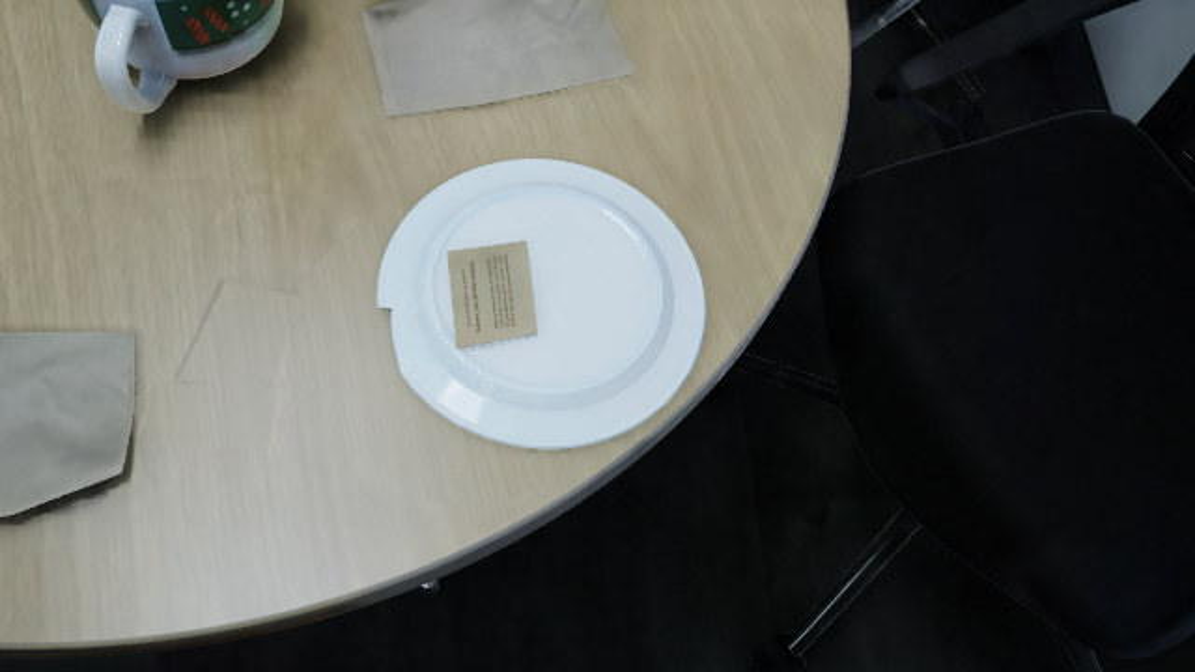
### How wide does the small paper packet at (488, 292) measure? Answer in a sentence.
The true width of the small paper packet at (488, 292) is 45 millimeters.

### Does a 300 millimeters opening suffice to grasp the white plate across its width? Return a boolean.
true

